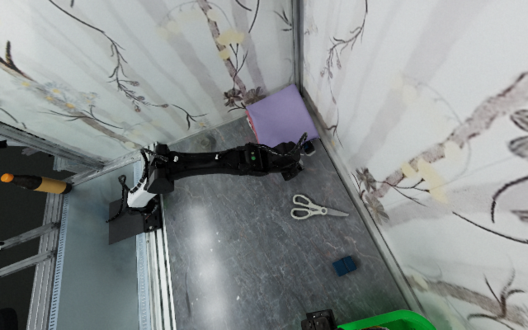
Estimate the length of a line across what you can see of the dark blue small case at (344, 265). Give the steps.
Physical size ≈ 6.1 cm
Edges: (335, 270), (353, 261)
Apparent size = √((353 - 335)² + (270 - 261)²) = 20 px
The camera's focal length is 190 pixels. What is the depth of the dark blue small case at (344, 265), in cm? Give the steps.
Depth = focal length × physical size / apparent size = 190 × 6.1 / 20 = 58.0 cm
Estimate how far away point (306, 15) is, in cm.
56.8
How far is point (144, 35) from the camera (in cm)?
53.3
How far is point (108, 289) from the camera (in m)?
0.701
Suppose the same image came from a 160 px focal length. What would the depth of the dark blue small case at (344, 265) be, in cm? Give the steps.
Depth = focal length × physical size / apparent size = 160 × 6.1 / 20 = 48.8 cm
